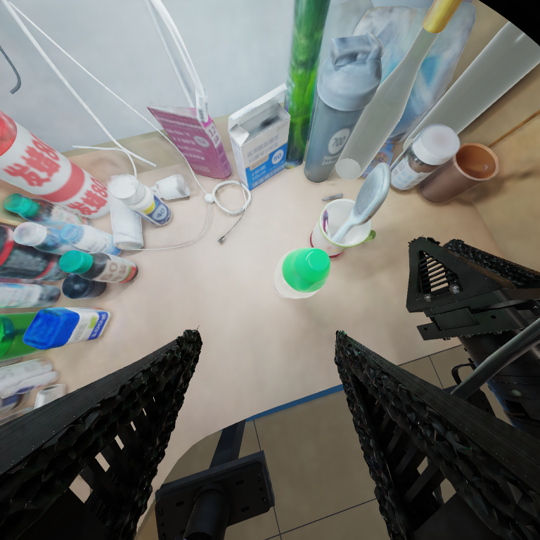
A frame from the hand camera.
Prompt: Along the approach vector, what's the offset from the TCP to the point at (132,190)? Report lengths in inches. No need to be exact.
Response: 10 in

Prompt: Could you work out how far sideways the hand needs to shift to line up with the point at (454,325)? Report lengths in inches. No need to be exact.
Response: Right 6 in

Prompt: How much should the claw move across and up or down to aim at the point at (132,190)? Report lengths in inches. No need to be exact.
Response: Left 10 in, then up 4 in

